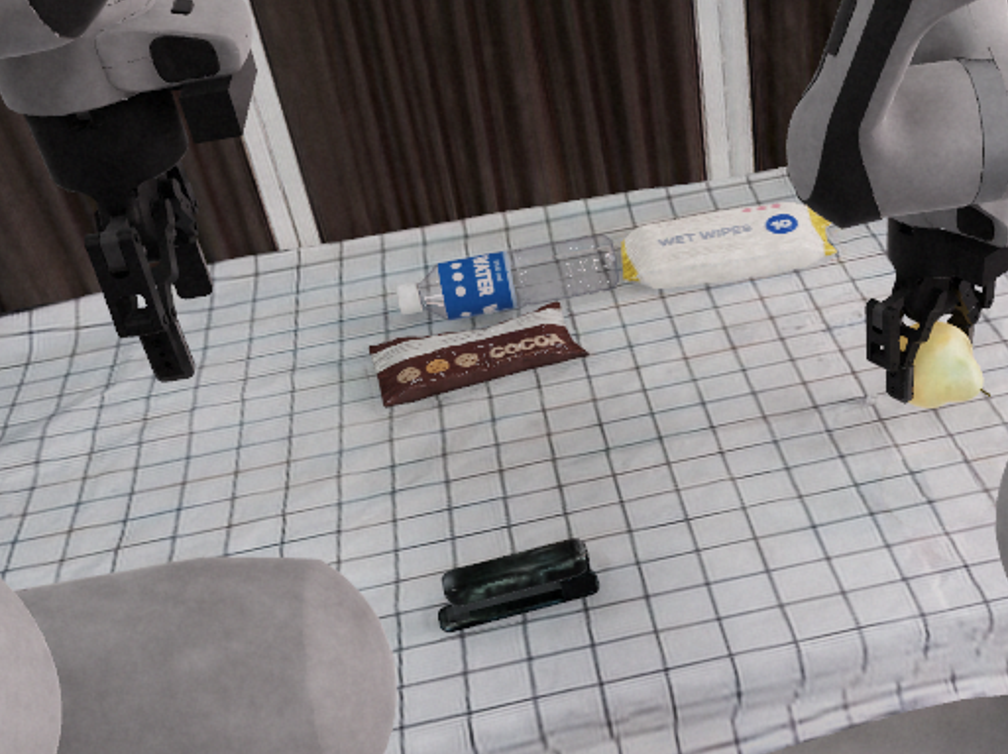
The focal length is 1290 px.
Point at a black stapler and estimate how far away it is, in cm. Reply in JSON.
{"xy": [470, 590], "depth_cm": 95.5}
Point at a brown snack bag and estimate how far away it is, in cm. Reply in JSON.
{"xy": [519, 344], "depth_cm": 125.2}
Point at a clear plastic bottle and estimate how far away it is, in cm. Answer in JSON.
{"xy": [598, 269], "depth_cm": 131.3}
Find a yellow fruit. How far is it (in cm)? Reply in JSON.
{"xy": [946, 381], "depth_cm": 104.5}
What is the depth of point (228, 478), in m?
1.164
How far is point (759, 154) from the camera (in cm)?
156.3
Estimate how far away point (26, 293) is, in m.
1.407
